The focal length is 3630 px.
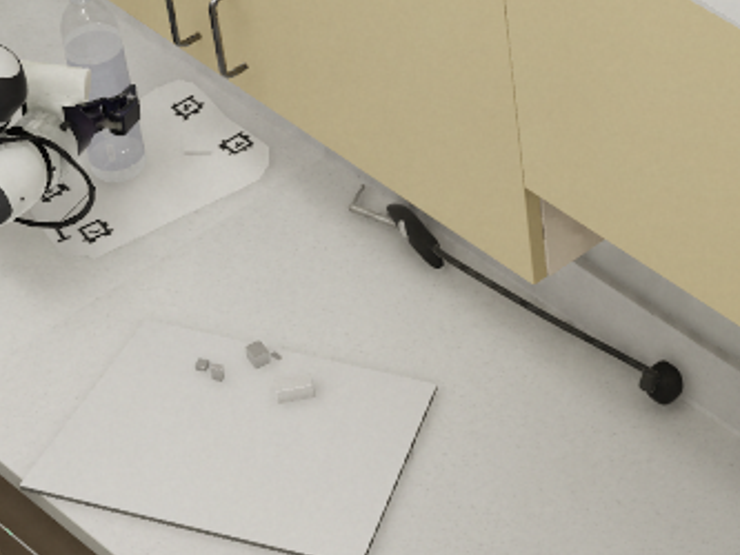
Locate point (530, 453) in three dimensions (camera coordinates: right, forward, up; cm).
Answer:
(18.3, 414.8, -20.2)

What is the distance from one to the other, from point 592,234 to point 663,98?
40.6cm

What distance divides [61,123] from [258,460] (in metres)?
0.504

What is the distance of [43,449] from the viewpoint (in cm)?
424.2

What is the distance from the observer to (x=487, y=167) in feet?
11.701

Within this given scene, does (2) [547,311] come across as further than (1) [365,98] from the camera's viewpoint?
Yes

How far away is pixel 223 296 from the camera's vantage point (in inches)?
173.66

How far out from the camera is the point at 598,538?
158.86 inches

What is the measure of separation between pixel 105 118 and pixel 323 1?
2.764 ft

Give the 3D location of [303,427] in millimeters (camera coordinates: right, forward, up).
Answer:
(-77, 4210, -174)

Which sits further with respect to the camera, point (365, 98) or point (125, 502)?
point (125, 502)

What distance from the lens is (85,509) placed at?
4159mm

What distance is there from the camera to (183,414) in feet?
13.941

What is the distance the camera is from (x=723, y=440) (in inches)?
162.57

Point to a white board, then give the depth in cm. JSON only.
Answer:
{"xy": [143, 425], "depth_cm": 424.2}

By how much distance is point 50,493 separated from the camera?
4.177 metres

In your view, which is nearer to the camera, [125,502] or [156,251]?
[125,502]

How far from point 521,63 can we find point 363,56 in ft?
0.920
